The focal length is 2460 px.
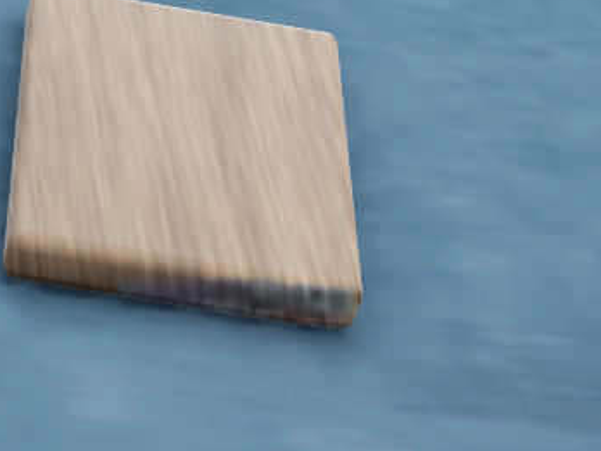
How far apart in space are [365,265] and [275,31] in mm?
83

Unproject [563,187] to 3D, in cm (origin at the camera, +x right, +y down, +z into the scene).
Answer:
(6.2, -0.9, 58.4)

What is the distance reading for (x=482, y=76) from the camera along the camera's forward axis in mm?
623

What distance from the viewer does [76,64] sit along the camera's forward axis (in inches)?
21.43

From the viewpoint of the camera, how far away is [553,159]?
59.5 cm

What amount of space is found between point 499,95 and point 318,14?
0.051m

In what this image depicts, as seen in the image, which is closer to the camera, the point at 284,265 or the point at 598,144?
the point at 284,265

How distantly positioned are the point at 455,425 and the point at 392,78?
0.145 metres

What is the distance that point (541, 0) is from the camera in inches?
26.55

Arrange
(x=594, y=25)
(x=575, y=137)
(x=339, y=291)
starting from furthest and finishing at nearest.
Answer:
1. (x=594, y=25)
2. (x=575, y=137)
3. (x=339, y=291)

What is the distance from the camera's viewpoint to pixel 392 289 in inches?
20.55

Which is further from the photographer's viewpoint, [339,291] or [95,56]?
[95,56]

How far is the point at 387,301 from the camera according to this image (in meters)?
0.517

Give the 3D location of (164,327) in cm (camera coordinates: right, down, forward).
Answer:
(-2.7, 2.0, 48.5)

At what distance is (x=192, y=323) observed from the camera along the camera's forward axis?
0.489 m

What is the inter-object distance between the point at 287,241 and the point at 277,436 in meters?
0.055

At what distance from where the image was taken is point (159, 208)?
0.502 metres
